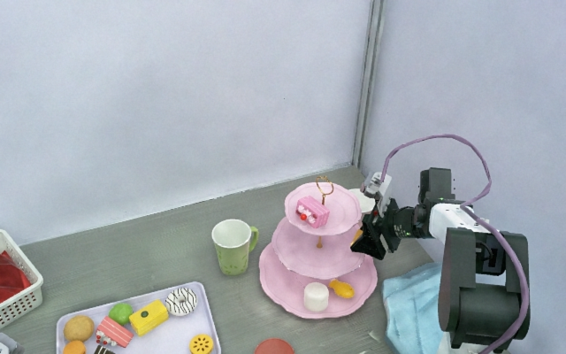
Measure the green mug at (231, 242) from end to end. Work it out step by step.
Physical span ≈ 12.3 cm
Opposite edges: (221, 269), (241, 220)
Span in the image = √((241 - 221)² + (269 - 220)²) = 53 px
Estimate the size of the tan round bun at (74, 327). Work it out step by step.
Physical span ≈ 5.7 cm
Opposite edges: (63, 327), (93, 329)
Span in the image = √((93 - 63)² + (329 - 327)²) = 30 px
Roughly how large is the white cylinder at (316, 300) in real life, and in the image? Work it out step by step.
Physical span ≈ 6.2 cm
Opposite edges: (316, 282), (316, 312)
Span in the image = 312 - 282 = 30 px
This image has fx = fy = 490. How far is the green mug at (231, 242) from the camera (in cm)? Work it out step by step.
Distance = focal length × physical span / span in the image = 490 × 12.3 / 53 = 113.7 cm
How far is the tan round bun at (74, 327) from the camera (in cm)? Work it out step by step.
Distance = focal length × physical span / span in the image = 490 × 5.7 / 30 = 93.1 cm
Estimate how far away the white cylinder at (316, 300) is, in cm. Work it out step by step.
Distance = focal length × physical span / span in the image = 490 × 6.2 / 30 = 101.3 cm
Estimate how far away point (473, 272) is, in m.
0.59
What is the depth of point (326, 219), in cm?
98.4
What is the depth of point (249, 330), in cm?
102.5
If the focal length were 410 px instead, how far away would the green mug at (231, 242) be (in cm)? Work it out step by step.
Distance = focal length × physical span / span in the image = 410 × 12.3 / 53 = 95.2 cm
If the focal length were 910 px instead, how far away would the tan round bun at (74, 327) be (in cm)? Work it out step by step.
Distance = focal length × physical span / span in the image = 910 × 5.7 / 30 = 172.9 cm
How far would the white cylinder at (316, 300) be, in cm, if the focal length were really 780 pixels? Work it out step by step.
Distance = focal length × physical span / span in the image = 780 × 6.2 / 30 = 161.2 cm
